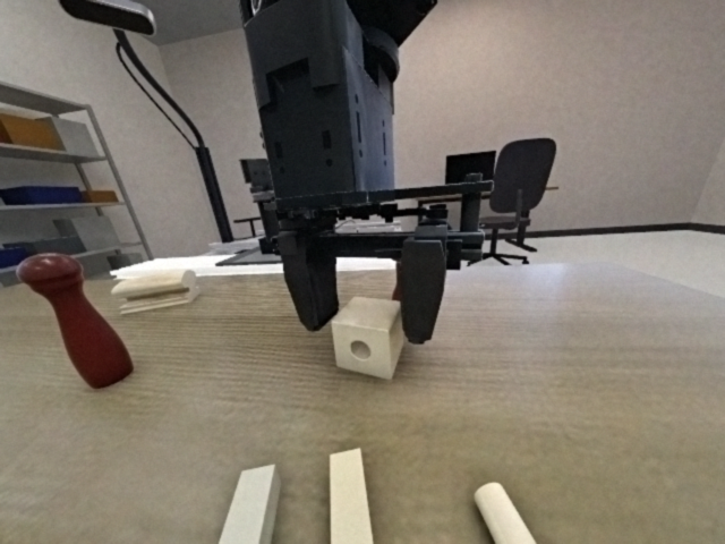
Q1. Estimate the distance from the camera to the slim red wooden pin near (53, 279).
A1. about 4 inches

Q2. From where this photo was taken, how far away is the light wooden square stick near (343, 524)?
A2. about 2 inches

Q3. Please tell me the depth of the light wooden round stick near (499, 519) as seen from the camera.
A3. about 2 inches

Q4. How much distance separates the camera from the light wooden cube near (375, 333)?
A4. about 4 inches

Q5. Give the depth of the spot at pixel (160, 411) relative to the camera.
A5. about 4 inches

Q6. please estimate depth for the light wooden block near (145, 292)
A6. about 8 inches

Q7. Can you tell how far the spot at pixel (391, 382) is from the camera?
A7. about 4 inches

